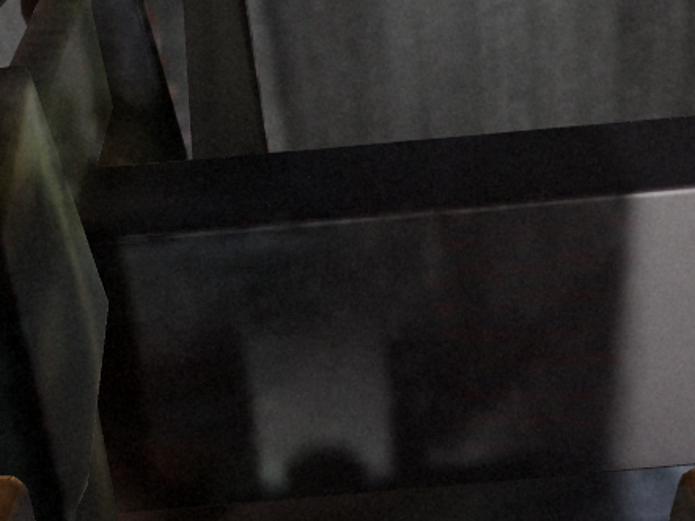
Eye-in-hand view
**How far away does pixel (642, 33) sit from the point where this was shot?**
105.4 cm

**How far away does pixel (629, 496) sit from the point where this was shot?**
17.0 cm

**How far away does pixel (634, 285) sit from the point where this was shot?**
15.7 cm

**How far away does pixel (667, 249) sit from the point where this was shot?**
15.4 cm

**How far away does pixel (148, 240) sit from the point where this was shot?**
15.1 cm

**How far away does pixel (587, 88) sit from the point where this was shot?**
108.1 cm

